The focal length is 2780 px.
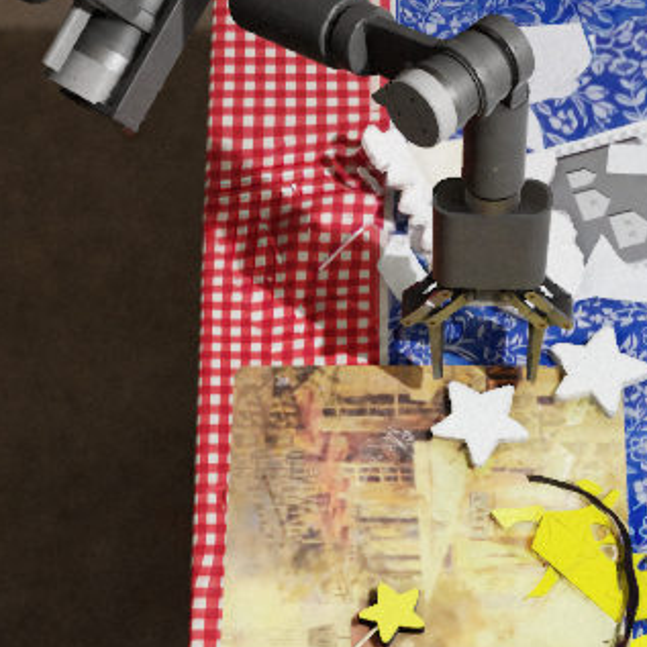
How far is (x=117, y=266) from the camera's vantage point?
323.3cm

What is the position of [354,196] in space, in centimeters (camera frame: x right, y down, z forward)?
(2.6, -10.8, 237.9)

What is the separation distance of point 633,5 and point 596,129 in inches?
5.48

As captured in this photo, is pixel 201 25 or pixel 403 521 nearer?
pixel 403 521

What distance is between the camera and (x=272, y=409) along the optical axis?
7.450 ft

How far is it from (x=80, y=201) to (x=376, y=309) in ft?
3.36

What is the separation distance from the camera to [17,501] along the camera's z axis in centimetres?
307.7

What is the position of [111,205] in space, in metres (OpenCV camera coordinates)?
(-0.250, -0.139, 3.277)

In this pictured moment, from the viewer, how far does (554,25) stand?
2468 millimetres

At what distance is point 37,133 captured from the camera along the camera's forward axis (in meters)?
3.33

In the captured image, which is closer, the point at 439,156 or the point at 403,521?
the point at 403,521

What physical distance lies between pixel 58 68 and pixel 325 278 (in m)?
0.32

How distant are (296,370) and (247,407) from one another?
0.05 m

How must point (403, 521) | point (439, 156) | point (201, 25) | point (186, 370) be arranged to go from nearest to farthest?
point (403, 521)
point (439, 156)
point (186, 370)
point (201, 25)

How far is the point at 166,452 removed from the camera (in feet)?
10.19

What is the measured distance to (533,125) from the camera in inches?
95.01

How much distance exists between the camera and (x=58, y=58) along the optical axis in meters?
2.14
